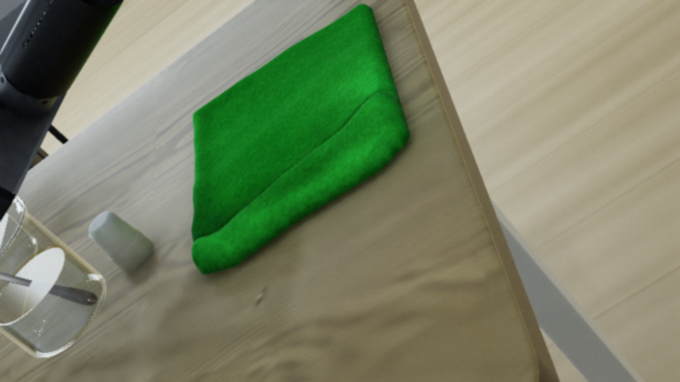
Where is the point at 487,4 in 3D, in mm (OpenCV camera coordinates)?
(300, -379, 2296)

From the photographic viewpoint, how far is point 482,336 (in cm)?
52.6

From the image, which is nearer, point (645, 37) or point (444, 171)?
point (444, 171)

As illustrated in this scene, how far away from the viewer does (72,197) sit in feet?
3.118

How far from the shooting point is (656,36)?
1.875 meters

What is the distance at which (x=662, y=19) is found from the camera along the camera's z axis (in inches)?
74.67

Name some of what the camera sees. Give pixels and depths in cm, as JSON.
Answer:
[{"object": "green cloth", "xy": [299, 103], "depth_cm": 77.4}, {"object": "tapered cap", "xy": [111, 231], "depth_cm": 77.4}]

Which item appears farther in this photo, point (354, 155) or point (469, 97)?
point (469, 97)

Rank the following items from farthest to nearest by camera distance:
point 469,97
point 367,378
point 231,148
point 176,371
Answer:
point 469,97
point 231,148
point 176,371
point 367,378

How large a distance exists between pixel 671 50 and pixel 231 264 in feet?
4.267

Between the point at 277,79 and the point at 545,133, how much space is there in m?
1.135

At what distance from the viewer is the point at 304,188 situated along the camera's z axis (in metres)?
0.693

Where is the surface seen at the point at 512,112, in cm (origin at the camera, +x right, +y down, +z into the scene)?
(30.4, -13.8, 198.9)

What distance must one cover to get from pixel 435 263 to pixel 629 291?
40.08 inches

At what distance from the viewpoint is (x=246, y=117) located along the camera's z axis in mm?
817

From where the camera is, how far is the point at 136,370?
2.297 ft

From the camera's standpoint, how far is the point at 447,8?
7.846 feet

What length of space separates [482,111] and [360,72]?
132.7 cm
